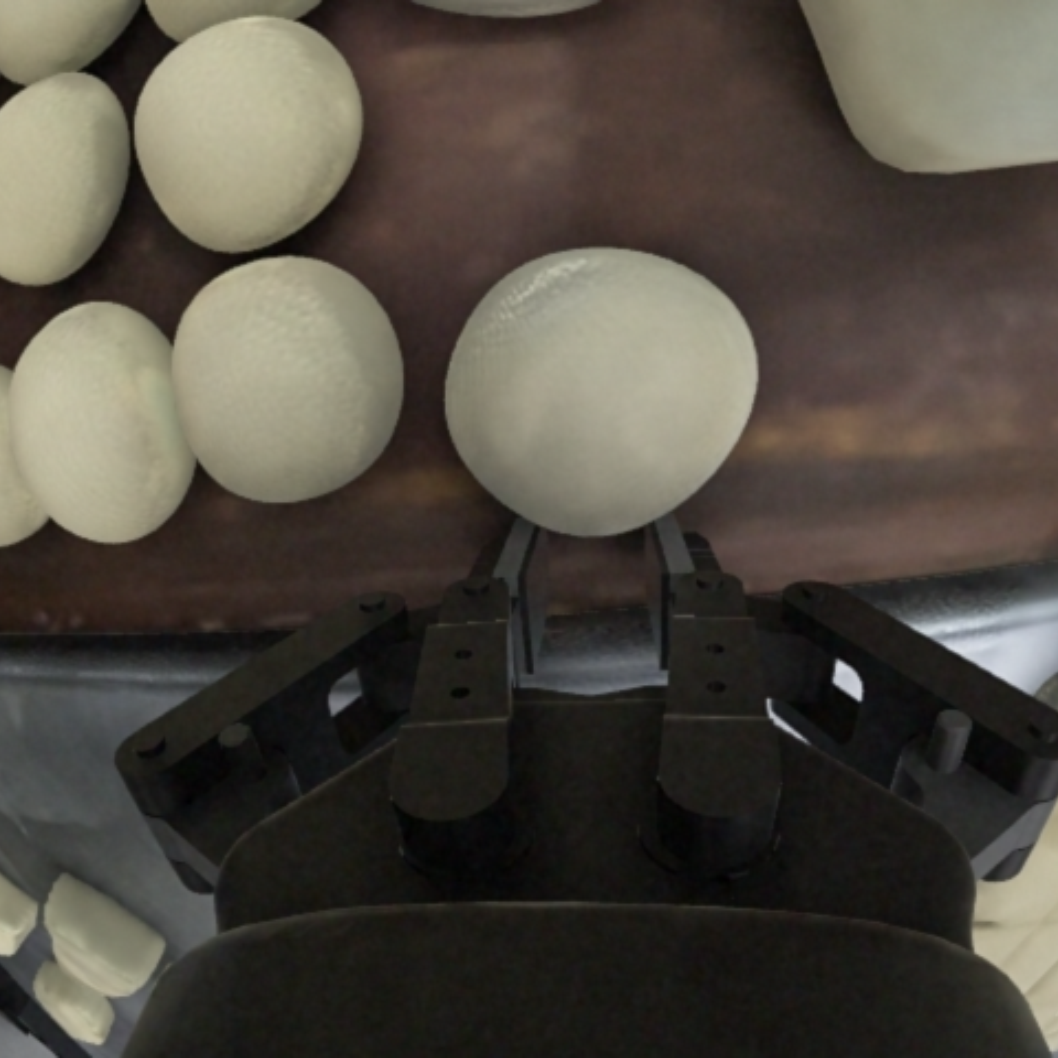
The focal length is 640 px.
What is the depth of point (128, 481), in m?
0.122
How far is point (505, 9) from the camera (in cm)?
11.0
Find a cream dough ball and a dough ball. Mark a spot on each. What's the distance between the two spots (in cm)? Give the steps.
Cream dough ball: at (662, 400), depth: about 11.7 cm
Dough ball: at (20, 212), depth: about 9.9 cm
Offset across the image: about 16.6 cm
Depth offset = 11.7 - 9.9 = 1.8 cm
Distance = sqrt(offset across the image^2 + depth offset^2) = sqrt(16.6^2 + 1.8^2) = 16.7 cm
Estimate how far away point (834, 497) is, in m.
0.162
